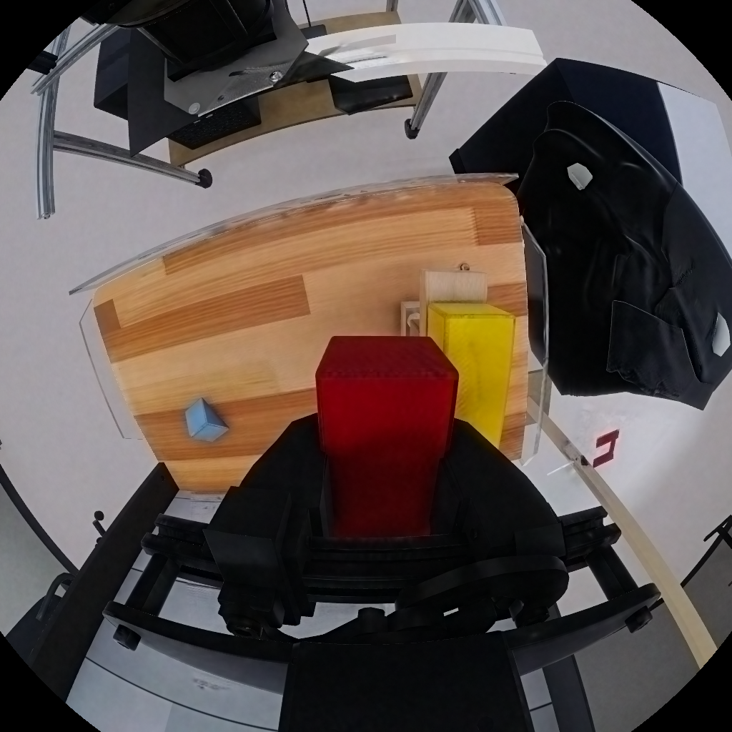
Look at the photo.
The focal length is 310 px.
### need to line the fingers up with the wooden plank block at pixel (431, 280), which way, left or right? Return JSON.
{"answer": "right"}

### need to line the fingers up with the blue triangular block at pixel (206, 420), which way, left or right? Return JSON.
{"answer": "left"}

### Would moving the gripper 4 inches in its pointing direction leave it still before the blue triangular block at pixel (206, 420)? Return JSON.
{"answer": true}

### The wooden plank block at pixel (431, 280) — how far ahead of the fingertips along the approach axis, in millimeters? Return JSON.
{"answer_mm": 56}

